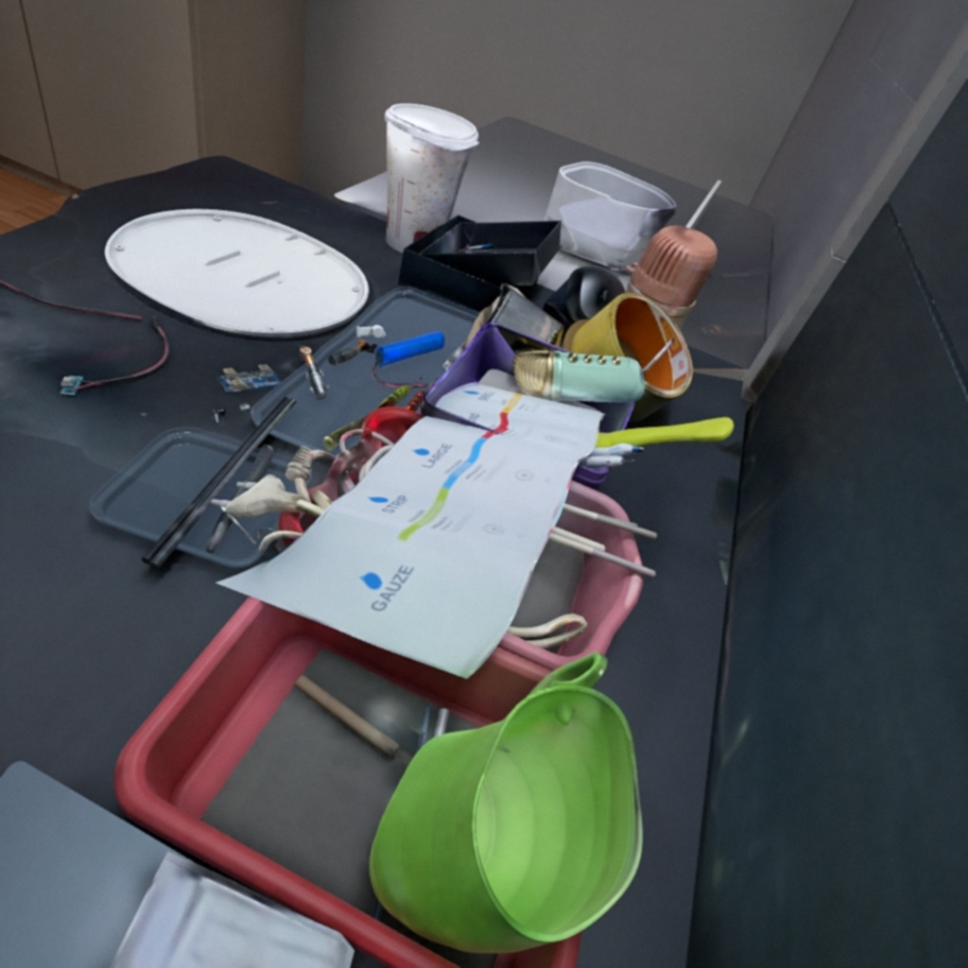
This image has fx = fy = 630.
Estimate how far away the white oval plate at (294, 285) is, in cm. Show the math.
Physical size ≈ 22.4 cm
Edges: (107, 241), (363, 305)
Apparent size = sqrt((363 - 107)^2 + (305 - 241)^2) = 264 px
Depth = focal length * physical size / apparent size = 630 * 22.4 / 264 = 53.5 cm
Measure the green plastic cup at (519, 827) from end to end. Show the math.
Physical size ≈ 10.4 cm
Edges: (382, 904), (636, 762)
Apparent size = sqrt((636 - 382)^2 + (904 - 762)^2) = 291 px
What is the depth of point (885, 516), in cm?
27.8
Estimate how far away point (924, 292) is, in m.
0.344
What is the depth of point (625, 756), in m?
0.228
